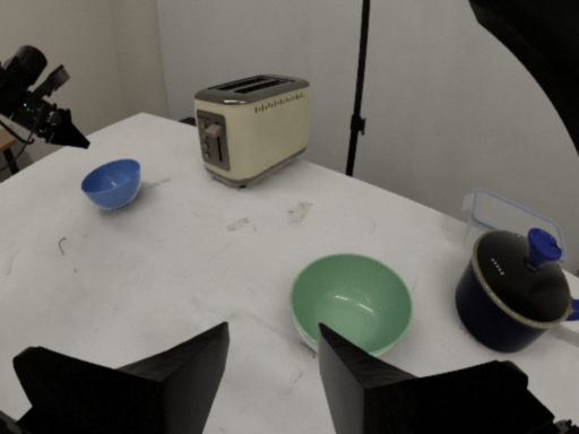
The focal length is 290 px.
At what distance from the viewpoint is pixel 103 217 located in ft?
1.554

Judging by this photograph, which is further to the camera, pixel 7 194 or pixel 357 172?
pixel 357 172

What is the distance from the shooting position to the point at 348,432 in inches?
2.63

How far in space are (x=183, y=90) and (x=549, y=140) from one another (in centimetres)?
179.0

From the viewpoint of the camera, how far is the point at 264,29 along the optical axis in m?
1.015

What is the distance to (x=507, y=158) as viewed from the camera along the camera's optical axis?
2.352 ft

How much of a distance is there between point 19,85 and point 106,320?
38.2 cm

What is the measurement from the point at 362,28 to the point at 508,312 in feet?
2.128

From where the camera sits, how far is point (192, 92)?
1.490m

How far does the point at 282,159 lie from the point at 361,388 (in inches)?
21.50

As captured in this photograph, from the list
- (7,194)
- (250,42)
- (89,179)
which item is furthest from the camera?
(250,42)

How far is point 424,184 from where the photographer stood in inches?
37.88

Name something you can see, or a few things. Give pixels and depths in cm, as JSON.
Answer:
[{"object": "cookware", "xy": [526, 279], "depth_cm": 24.6}, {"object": "blue bowl", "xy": [124, 175], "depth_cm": 54.0}, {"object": "dark blue saucepan", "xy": [518, 336], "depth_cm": 23.3}, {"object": "light stand", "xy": [365, 7], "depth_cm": 52.9}]

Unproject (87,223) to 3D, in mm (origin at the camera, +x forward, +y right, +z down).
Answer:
(459, -391, 12)

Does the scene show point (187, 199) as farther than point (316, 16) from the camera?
No

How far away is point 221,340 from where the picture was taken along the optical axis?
0.331 feet

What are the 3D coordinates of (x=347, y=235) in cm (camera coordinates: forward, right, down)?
(44.6, 9.2, 3.0)

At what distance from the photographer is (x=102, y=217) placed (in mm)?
474
